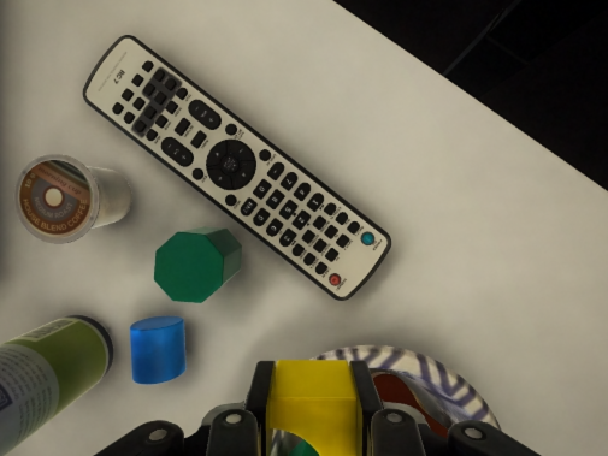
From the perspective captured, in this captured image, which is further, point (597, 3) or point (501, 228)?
point (597, 3)

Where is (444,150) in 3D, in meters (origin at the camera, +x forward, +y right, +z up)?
(0.228, 0.089, 0.049)

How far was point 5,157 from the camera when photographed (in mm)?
244

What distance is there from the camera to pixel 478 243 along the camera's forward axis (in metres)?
0.23

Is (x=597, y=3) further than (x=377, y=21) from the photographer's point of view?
No

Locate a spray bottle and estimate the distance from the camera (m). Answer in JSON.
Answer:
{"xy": [18, 378], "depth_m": 0.178}

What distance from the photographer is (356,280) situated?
215mm

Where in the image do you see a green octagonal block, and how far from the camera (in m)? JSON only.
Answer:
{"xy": [210, 255], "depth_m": 0.198}

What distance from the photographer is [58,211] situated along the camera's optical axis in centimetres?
19.5

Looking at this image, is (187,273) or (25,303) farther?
(25,303)

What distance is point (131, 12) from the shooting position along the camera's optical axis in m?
0.23

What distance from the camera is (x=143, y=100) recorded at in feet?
0.70

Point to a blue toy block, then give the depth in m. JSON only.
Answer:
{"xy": [152, 359], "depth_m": 0.217}

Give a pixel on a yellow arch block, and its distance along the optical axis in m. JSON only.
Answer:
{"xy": [316, 407], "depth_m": 0.117}

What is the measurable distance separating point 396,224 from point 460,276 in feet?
0.17

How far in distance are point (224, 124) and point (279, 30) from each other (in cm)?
7.4

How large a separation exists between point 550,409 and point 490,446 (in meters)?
0.20

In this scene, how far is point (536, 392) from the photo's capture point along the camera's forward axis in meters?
0.23

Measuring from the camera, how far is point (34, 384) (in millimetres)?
183

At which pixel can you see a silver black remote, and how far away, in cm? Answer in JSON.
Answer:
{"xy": [223, 143], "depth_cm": 21.1}

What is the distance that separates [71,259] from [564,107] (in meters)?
1.13

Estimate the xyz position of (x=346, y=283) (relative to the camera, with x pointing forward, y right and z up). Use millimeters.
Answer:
(215, 25, -32)

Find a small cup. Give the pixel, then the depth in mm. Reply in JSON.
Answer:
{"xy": [51, 189], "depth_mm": 195}
